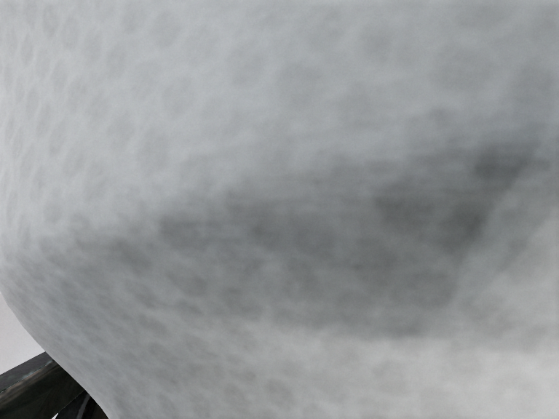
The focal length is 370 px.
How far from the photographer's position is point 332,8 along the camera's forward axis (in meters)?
0.03

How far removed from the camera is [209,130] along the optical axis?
2.6 centimetres

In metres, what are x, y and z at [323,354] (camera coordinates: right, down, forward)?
(0.004, 0.012, 0.031)

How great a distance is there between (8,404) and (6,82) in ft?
0.17

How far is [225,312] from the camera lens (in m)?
0.03

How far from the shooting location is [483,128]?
0.068 feet

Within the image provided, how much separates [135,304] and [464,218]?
2.9 centimetres

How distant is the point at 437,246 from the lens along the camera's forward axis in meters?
0.02

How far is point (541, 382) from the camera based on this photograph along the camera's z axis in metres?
0.03

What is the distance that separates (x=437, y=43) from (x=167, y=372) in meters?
0.04

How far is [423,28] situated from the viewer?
0.075 feet

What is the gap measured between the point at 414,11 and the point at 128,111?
2.2 centimetres

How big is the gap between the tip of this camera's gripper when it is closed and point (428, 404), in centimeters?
6.9

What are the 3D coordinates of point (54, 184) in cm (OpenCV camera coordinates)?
(-2.0, -0.2, 3.3)

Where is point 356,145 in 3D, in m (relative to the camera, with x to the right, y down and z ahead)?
(0.005, -0.004, 0.022)

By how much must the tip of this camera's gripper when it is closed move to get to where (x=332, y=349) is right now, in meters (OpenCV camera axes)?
(-0.001, -0.025, -0.065)

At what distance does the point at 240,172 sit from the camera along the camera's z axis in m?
0.02

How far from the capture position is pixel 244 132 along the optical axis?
2.5cm

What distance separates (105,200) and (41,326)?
0.096ft
